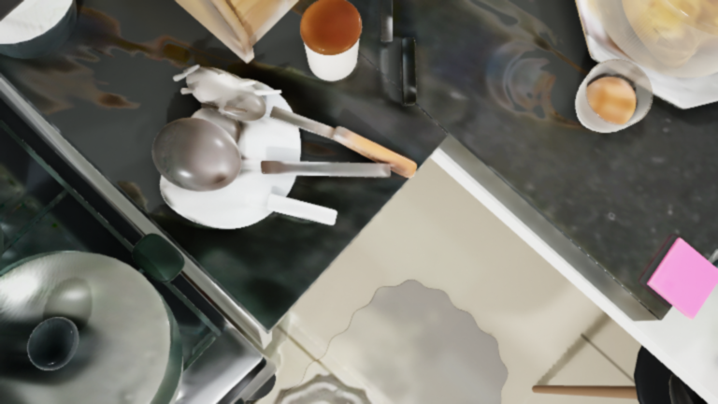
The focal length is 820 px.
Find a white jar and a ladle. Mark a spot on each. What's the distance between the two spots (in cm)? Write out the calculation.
White jar: pixel (346, 63), depth: about 96.5 cm
Ladle: pixel (193, 156), depth: about 90.1 cm
Difference in the image plane: about 20.1 cm
Depth difference = 96.5 - 90.1 = 6.4 cm
Distance = sqrt(difference in the image plane^2 + depth difference^2) = sqrt(20.1^2 + 6.4^2) = 21.1 cm
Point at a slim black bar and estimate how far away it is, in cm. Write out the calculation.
Pixel: (409, 42)
Edges: (407, 37), (409, 105)
Size in pixels = sqrt((409 - 407)^2 + (105 - 37)^2) = 68 px
Actual size: about 8.7 cm
Distance = focal length * actual size / size in pixels = 820 * 8.7 / 68 = 104.9 cm
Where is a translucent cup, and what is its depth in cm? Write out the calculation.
Pixel: (628, 86)
Edges: (577, 95), (652, 95)
Size in pixels = 652 - 577 = 75 px
Actual size: about 8.7 cm
Distance = focal length * actual size / size in pixels = 820 * 8.7 / 75 = 95.1 cm
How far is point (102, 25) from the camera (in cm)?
98.7
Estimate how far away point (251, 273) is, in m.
0.944
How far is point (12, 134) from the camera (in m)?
0.990
